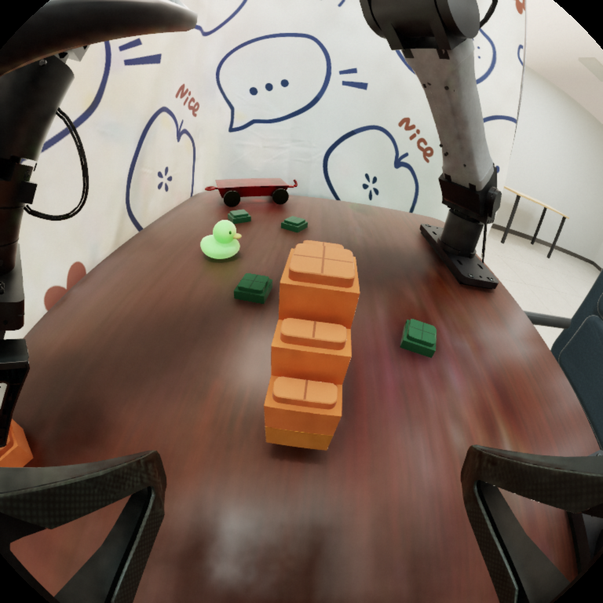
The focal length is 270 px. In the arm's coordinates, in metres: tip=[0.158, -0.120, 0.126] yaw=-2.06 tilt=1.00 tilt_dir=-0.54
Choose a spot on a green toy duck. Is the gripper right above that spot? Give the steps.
Green toy duck: at (221, 235)
Spot straight below the gripper: (296, 517)
Error right in the picture ≈ -0.093 m
Error up in the picture ≈ 0.264 m
Picture right, in the arm's axes = (cos(yaw), sin(yaw)) = (cos(-2.06), sin(-2.06)) = (-0.470, -0.883)
Picture up, in the arm's axes = (-sin(yaw), cos(yaw)) = (0.883, -0.470)
Move = error right × picture right + error up × picture up = -0.093 × (-0.470, -0.883) + 0.264 × (0.883, -0.470) = (0.277, -0.042) m
Goal = tip + move = (0.158, -0.120) + (0.277, -0.042) = (0.435, -0.162) m
Length of the move = √(0.277² + (-0.042)²) = 0.280 m
Lined up (within 0.02 m)? 0.280 ≥ 0.02, so no
